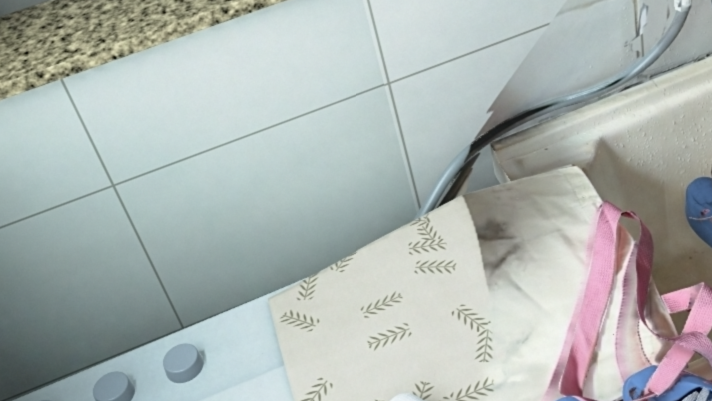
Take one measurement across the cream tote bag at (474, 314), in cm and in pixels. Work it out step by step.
Actual size ≈ 41.3 cm
Edge pixels: (283, 361), (650, 272)
Apparent size = sqrt((650 - 283)^2 + (361 - 272)^2) = 378 px
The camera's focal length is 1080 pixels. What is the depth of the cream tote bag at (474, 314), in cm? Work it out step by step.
Depth = focal length * actual size / apparent size = 1080 * 41.3 / 378 = 118.0 cm
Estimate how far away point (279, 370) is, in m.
1.189
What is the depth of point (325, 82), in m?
1.267
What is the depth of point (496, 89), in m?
1.369
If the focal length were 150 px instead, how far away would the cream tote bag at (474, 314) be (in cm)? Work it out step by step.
Depth = focal length * actual size / apparent size = 150 * 41.3 / 378 = 16.4 cm
